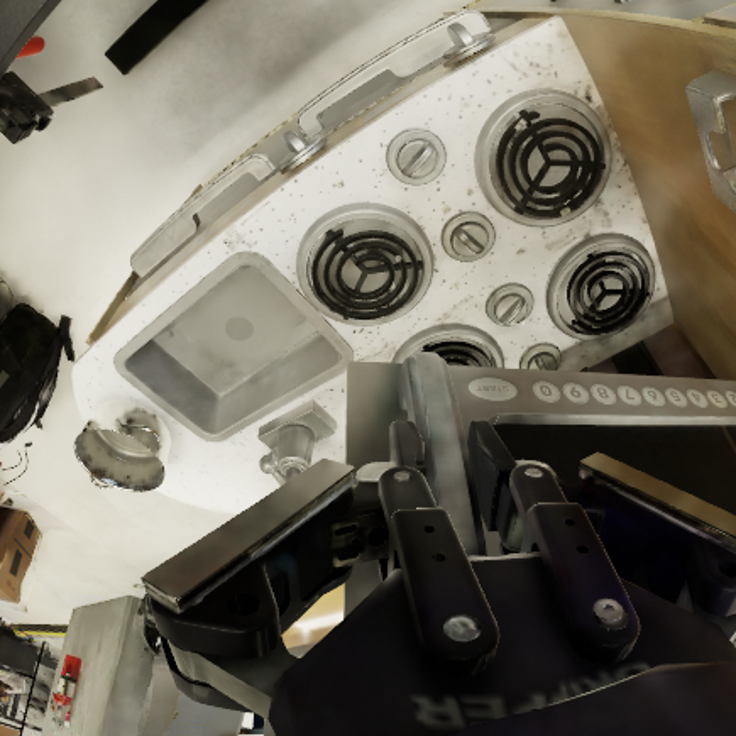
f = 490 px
<question>How far back from pixel <716, 560> is pixel <9, 408> along the optical axis? Reply in plain English.</question>
<answer>by 0.953 metres</answer>
<question>Check whether the distance from the camera to pixel <560, 92> exceeds 0.7 metres.</question>
<answer>No.</answer>
<question>how far is pixel <9, 408> from pixel <560, 92> in real life
Reply in plain English.</question>
<answer>About 1.327 metres.</answer>
<question>What is the depth value of pixel <170, 244>? Reply in plain English.</question>
<answer>The camera is 0.588 metres from pixel <170, 244>.</answer>
<question>please estimate depth for pixel <679, 523>
Reply in plain English.</question>
<answer>0.094 metres from the camera.</answer>
<question>Is pixel <711, 175> nearer the camera than pixel <298, 516>, or is it the reverse? Reply in plain English.</question>
<answer>Pixel <298, 516> is in front.</answer>
<question>What distance is there between pixel <298, 516> and pixel <679, 523>? Reply in plain English.</question>
<answer>About 0.087 metres.</answer>
